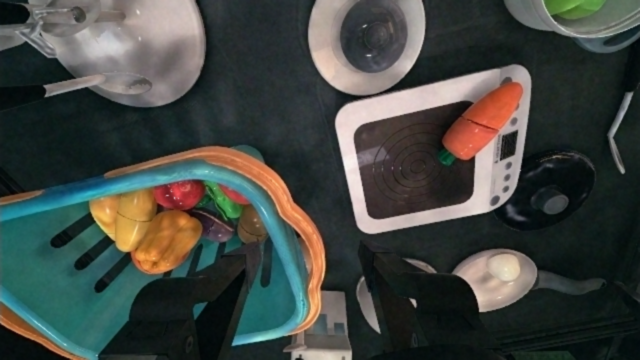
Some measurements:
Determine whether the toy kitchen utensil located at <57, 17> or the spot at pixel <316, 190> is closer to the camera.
the toy kitchen utensil located at <57, 17>
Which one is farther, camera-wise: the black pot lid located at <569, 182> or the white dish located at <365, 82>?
the black pot lid
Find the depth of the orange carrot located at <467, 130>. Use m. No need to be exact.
about 0.22 m
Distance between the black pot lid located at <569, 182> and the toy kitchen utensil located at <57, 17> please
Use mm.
about 455 mm
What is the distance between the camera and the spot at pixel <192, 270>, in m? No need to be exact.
about 0.38 m
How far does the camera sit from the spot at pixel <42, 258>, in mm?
about 237 mm
